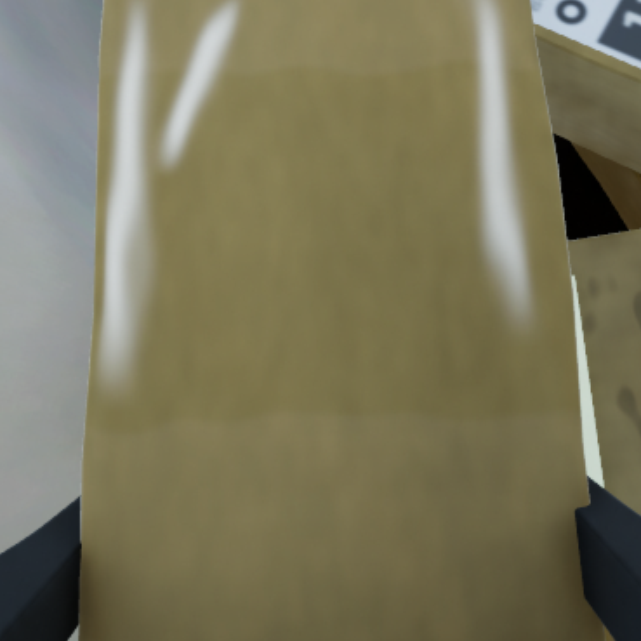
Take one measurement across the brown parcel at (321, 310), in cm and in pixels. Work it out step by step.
Actual span ≈ 6.1 cm
Opposite edges: (92, 318), (574, 302)
Apparent span = √((574 - 92)² + (318 - 302)²) = 482 px
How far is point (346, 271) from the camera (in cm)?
8.2
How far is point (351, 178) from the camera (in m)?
0.085
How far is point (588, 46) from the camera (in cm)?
18.1
